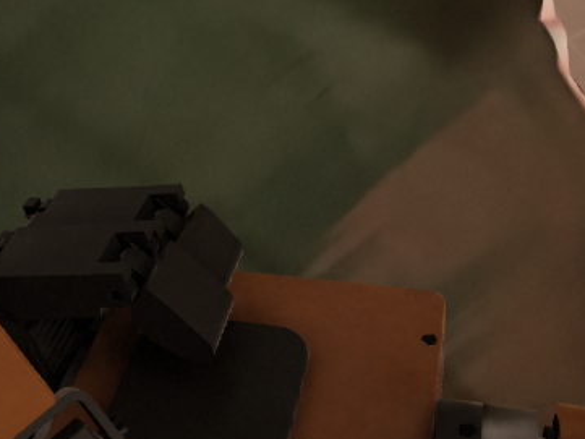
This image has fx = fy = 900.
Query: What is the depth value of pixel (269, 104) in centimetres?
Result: 53.6
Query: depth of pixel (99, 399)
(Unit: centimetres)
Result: 29.5
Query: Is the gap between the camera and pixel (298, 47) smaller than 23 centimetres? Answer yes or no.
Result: no
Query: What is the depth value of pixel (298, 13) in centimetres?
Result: 51.8
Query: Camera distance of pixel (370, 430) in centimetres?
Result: 28.1
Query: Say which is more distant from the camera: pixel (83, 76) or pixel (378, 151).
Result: pixel (83, 76)
